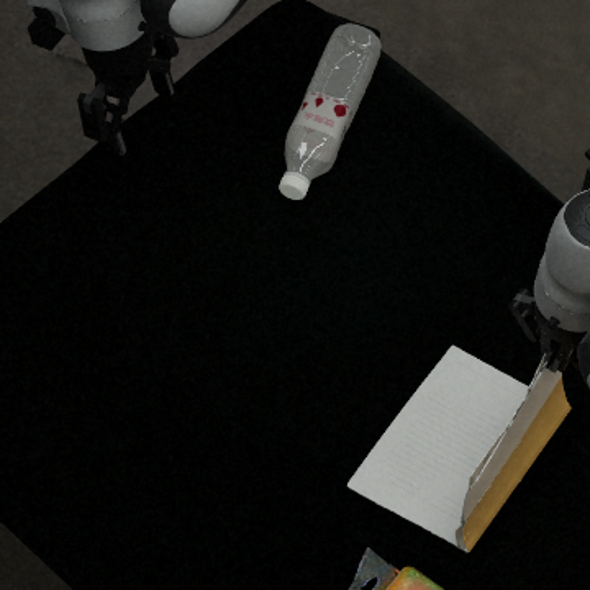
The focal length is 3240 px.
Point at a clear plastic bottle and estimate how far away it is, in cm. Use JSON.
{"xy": [348, 59], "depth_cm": 370.3}
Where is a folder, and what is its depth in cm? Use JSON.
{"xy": [484, 444], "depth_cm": 352.8}
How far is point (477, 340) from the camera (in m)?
3.606
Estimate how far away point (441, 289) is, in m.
3.633
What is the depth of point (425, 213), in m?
3.681
